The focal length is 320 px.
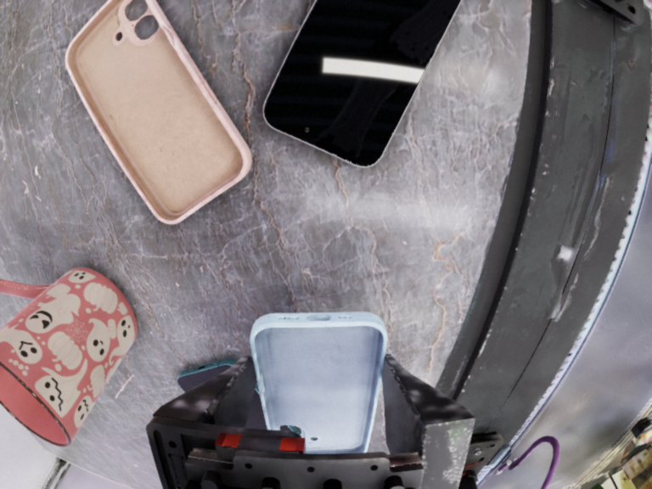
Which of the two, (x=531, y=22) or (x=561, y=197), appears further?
(x=561, y=197)

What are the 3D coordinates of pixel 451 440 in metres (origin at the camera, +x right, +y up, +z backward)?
(0.048, -0.075, -0.101)

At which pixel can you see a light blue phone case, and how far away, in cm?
[338,354], 18.2 cm

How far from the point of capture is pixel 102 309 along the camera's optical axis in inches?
7.52

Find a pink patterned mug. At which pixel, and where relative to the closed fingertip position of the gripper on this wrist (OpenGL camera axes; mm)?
(94, 324), offset (-157, 24, 0)

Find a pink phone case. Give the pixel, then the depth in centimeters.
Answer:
(143, 109), 16.2 centimeters

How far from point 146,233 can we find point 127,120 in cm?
7.8

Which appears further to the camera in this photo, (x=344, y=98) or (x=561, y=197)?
(x=561, y=197)

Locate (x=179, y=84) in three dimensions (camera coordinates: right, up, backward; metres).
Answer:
(-0.085, 0.093, -0.157)

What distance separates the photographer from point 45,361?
5.10 inches

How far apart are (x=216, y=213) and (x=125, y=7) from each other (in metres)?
0.155

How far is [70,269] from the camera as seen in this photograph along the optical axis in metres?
0.214

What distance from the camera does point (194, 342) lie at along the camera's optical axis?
240 mm

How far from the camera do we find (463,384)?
0.849ft

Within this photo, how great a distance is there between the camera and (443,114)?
0.554 feet

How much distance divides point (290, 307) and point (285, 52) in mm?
166

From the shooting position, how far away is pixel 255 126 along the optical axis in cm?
17.3

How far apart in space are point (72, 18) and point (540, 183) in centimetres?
34.7

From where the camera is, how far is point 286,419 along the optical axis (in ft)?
0.684

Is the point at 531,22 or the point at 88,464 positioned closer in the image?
the point at 531,22

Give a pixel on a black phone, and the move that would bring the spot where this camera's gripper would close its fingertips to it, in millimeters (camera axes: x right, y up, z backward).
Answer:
[326, 108], offset (4, 152, 20)
